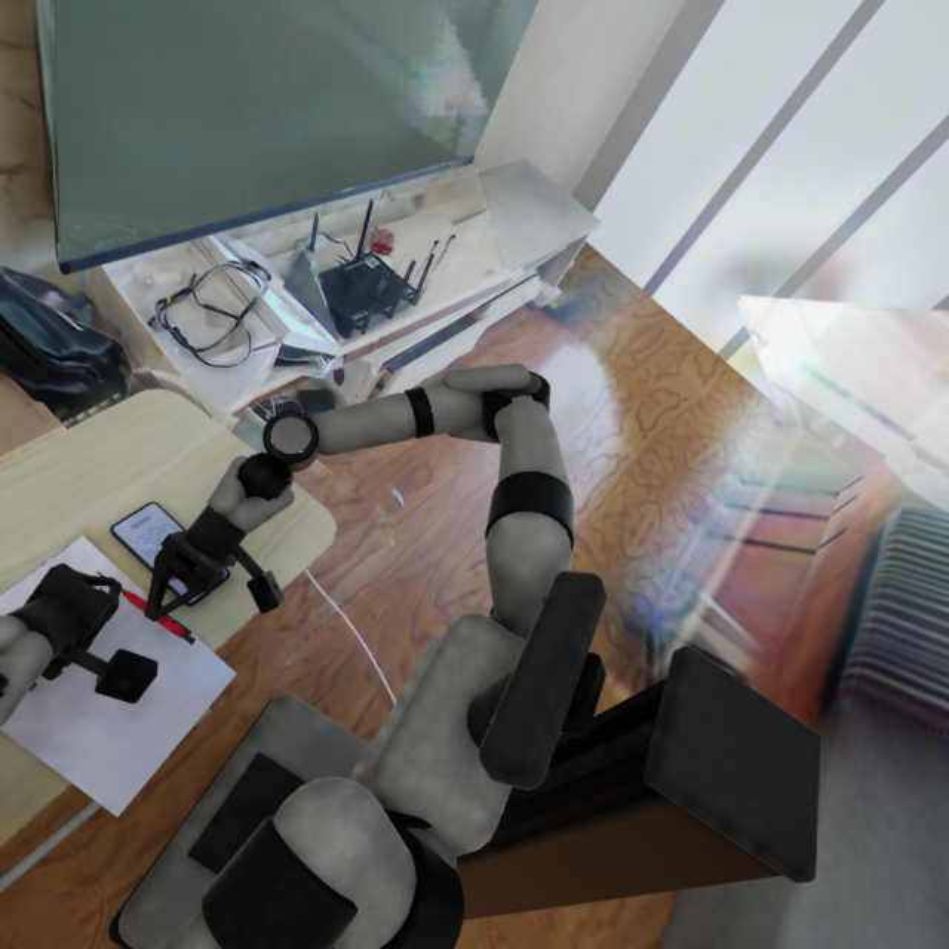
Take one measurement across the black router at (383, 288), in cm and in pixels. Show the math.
True span: about 19.8 cm
Opposite edges: (345, 263), (409, 306)
Span in the image = sqrt((409 - 345)^2 + (306 - 263)^2) = 77 px
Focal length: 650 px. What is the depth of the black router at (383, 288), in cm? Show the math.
Distance = focal length * true span / span in the image = 650 * 19.8 / 77 = 167.1 cm
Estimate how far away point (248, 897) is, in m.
0.40
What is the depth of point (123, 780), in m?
0.75
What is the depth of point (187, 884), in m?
1.11
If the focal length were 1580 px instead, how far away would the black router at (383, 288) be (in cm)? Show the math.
Distance = focal length * true span / span in the image = 1580 * 19.8 / 77 = 406.3 cm
